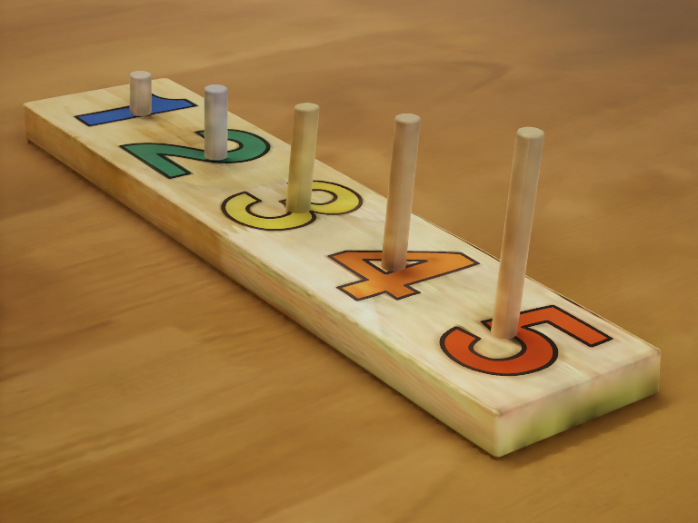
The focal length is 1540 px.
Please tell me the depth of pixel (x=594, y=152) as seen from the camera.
50.9 cm

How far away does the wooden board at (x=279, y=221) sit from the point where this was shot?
41.3 cm

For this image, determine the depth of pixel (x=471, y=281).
38.8 cm

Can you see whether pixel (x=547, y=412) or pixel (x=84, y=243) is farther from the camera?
Pixel (x=84, y=243)

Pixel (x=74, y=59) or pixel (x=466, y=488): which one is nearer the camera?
Pixel (x=466, y=488)

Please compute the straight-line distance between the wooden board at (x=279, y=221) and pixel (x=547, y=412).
10.5 cm

